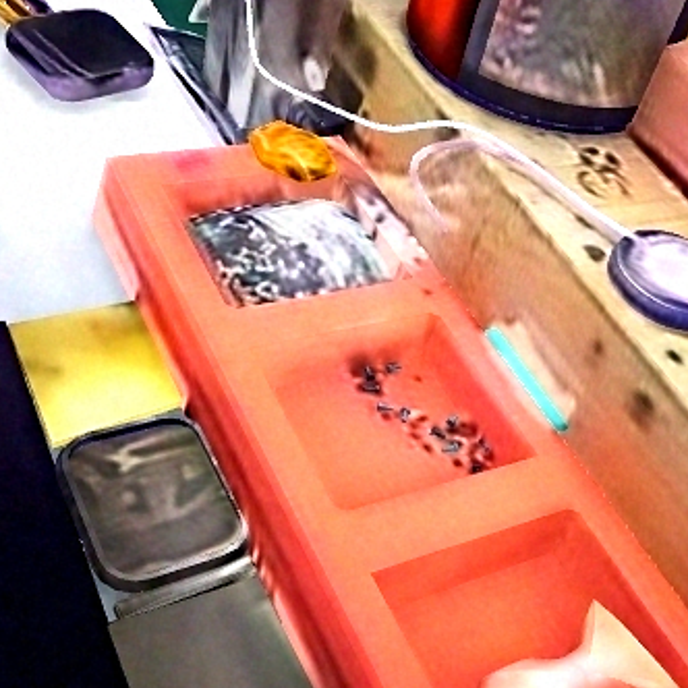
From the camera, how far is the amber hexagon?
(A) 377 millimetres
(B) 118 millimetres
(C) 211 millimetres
A
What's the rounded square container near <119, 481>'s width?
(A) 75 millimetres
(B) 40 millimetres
B
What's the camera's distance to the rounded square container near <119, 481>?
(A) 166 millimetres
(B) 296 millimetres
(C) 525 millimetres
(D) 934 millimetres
B
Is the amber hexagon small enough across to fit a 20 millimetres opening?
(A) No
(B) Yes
A
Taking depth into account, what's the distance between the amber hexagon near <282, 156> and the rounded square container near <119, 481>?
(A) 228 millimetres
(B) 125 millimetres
B
